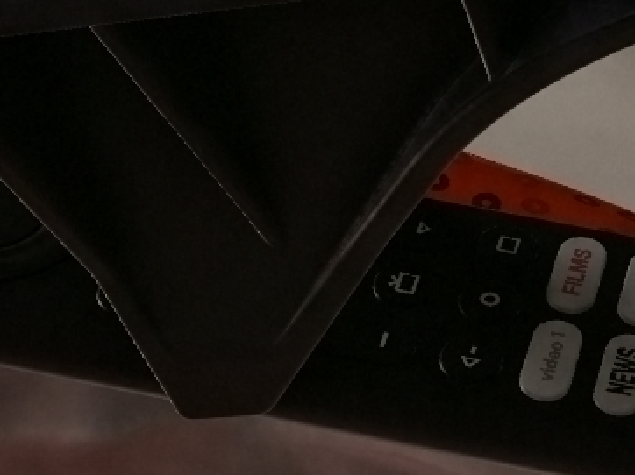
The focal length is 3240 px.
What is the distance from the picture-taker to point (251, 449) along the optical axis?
0.52m

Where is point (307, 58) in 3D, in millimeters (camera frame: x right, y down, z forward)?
(-1, -20, 354)

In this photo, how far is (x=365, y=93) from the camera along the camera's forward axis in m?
0.36

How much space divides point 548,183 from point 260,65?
157 mm

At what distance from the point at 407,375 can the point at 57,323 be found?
4.4 cm

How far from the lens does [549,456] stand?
395 millimetres

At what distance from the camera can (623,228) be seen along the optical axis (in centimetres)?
49.8

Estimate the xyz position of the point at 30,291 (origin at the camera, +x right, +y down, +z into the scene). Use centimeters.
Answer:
(-3.6, 0.7, 40.5)

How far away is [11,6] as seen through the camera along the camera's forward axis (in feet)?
1.10

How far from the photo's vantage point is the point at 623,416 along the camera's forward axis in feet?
1.28

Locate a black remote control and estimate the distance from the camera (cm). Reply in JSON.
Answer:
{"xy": [546, 365], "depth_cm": 39.6}

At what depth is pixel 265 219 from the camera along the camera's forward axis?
1.215 feet

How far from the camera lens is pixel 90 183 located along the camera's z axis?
37.5 centimetres
